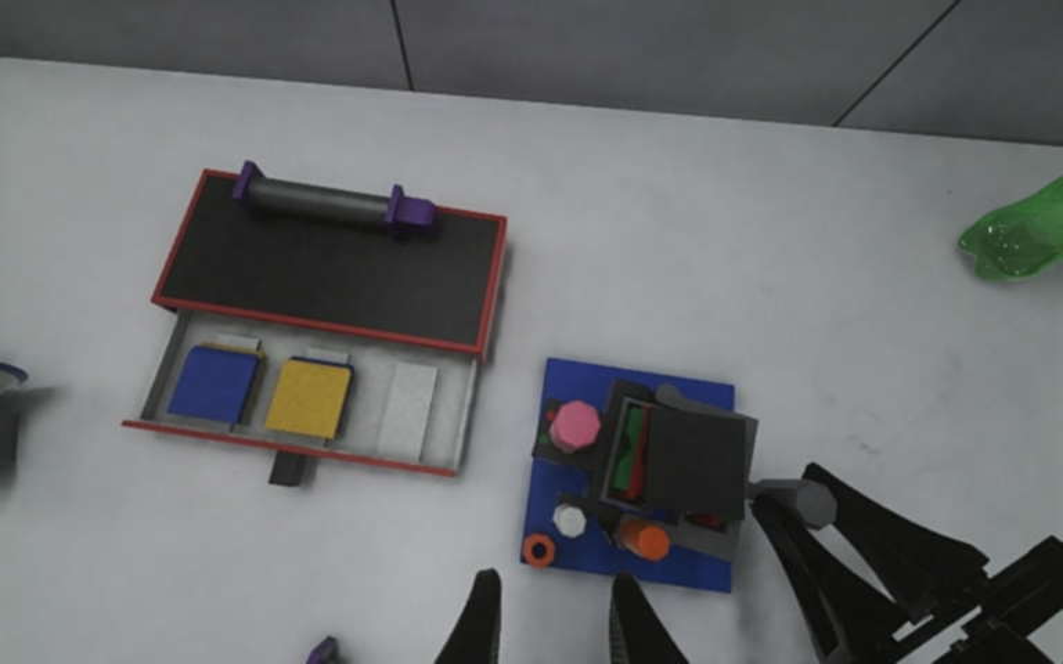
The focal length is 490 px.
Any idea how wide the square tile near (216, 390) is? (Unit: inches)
2.0 inches
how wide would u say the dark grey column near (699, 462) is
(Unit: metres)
0.049 metres
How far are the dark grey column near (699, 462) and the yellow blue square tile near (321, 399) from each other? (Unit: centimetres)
25.6 centimetres
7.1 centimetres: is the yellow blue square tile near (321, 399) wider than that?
no
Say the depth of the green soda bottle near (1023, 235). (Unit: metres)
0.378 metres
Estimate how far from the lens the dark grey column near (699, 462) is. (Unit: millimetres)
227 millimetres
